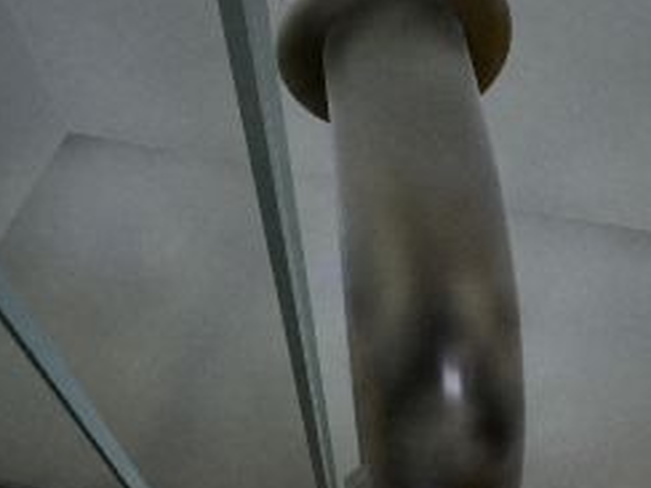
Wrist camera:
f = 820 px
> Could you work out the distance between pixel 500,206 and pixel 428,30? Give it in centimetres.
Approx. 2.4 cm.
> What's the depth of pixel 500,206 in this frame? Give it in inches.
Approx. 3.5 in.
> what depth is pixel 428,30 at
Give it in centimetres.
Approx. 9.7 cm.
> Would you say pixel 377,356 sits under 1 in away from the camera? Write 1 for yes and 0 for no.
0
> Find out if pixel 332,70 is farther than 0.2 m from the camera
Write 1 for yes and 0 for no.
0
